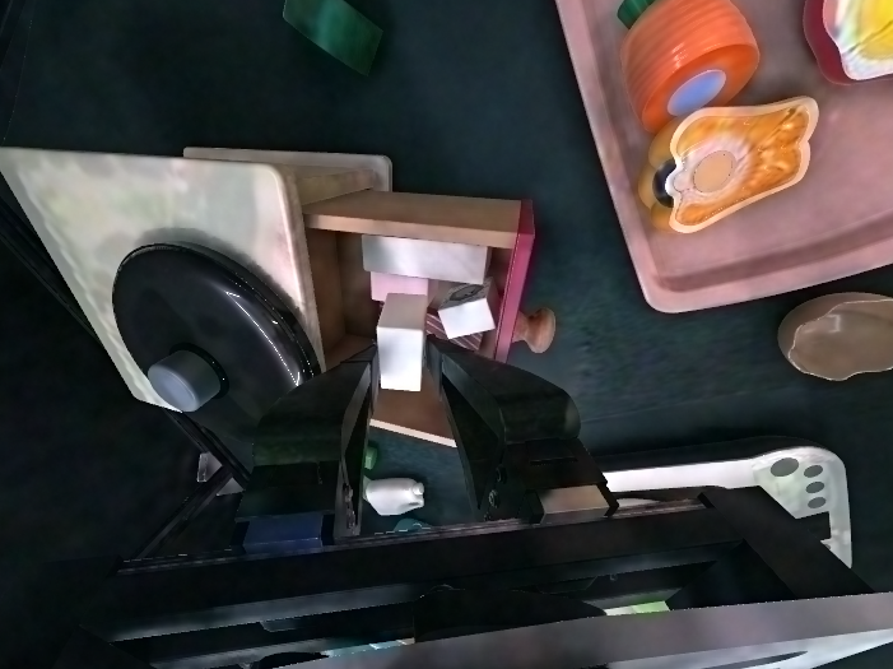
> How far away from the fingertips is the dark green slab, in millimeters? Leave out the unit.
149
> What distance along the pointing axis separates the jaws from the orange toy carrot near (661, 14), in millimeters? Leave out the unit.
31
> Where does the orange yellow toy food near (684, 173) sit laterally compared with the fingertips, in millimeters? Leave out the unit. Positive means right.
+125
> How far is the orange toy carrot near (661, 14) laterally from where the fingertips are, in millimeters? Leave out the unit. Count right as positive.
+99
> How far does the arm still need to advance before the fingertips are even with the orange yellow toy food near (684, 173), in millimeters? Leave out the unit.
19
